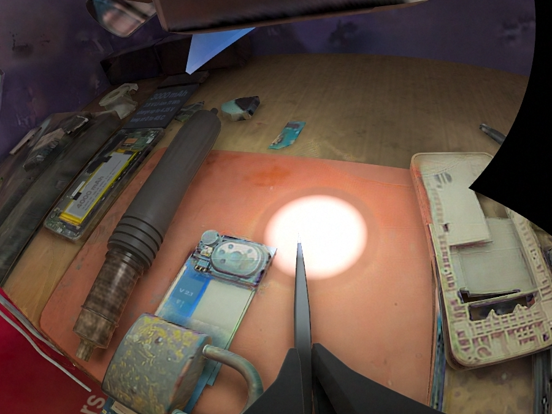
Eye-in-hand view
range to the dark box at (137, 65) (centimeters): 42.8
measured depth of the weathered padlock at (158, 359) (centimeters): 11.6
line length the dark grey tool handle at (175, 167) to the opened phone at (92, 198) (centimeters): 10.2
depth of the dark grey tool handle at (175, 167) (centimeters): 20.0
